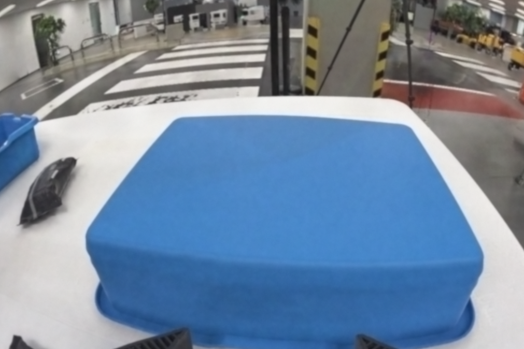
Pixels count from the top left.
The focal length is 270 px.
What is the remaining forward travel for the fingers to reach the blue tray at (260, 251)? ~21 mm
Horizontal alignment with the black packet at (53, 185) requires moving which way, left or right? left
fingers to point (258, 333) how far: ~45 mm
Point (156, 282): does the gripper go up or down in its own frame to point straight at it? up
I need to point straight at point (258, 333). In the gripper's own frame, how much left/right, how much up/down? 14 mm to the left, 18 mm down
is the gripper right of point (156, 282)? yes
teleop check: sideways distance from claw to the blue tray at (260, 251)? 8 mm to the left
